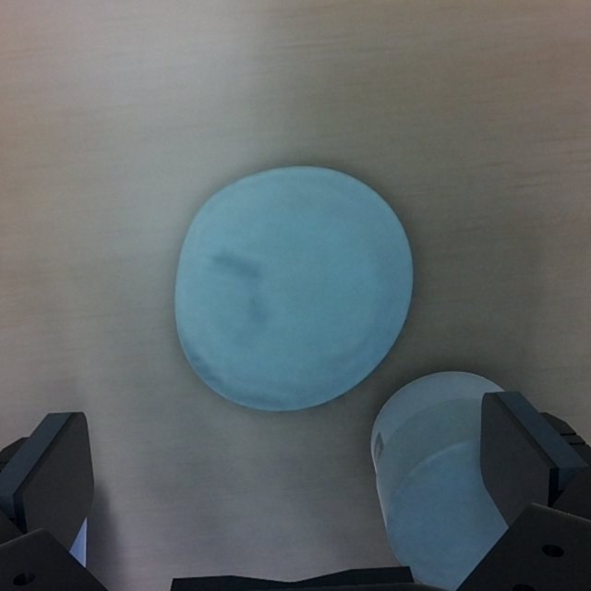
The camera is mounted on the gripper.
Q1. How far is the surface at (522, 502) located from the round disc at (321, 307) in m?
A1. 0.101 metres

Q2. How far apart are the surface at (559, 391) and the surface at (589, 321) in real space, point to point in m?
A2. 0.026 metres

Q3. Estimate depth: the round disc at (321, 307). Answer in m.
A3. 0.214 metres

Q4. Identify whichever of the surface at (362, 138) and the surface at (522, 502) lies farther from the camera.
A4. the surface at (362, 138)

